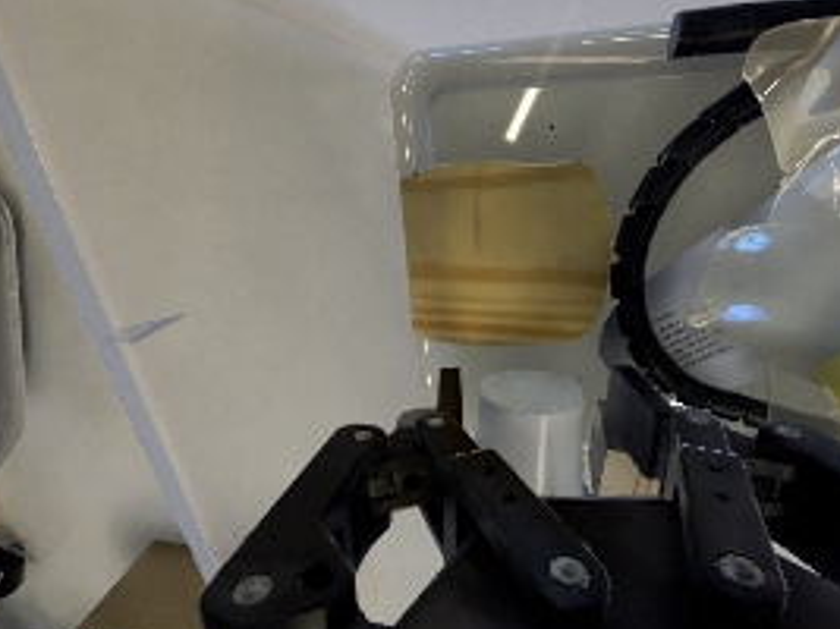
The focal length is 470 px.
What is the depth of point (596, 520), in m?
0.09
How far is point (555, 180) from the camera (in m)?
0.14
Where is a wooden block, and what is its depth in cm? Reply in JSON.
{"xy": [504, 246], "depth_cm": 15.5}
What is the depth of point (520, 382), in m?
0.17
